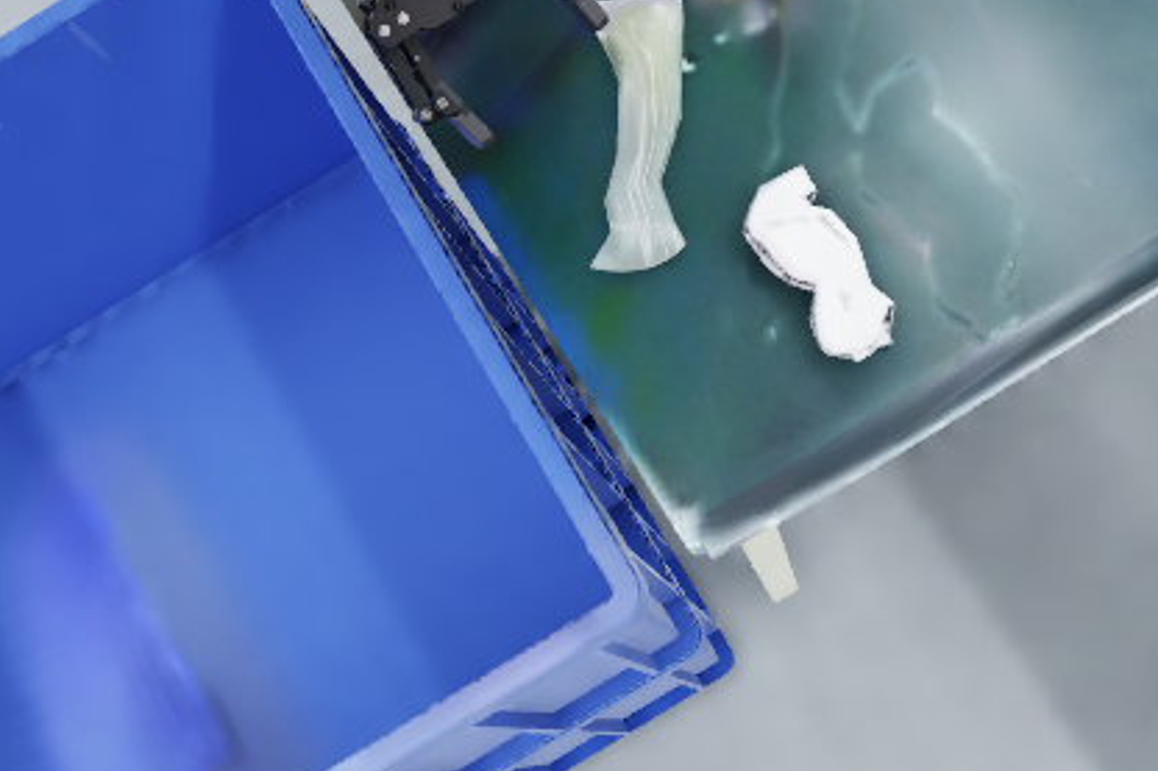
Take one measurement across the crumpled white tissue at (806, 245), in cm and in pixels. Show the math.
Real span ≈ 11.3 cm
Edges: (764, 183), (876, 349)
Span in the image = √((876 − 764)² + (349 − 183)²) = 200 px
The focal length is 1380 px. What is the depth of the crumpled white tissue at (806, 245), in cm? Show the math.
Depth = focal length × real span / span in the image = 1380 × 11.3 / 200 = 78.0 cm
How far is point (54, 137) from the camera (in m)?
1.015
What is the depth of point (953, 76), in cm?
76.3
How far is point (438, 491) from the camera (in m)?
1.178
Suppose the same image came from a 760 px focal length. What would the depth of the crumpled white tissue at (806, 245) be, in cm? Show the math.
Depth = focal length × real span / span in the image = 760 × 11.3 / 200 = 42.9 cm
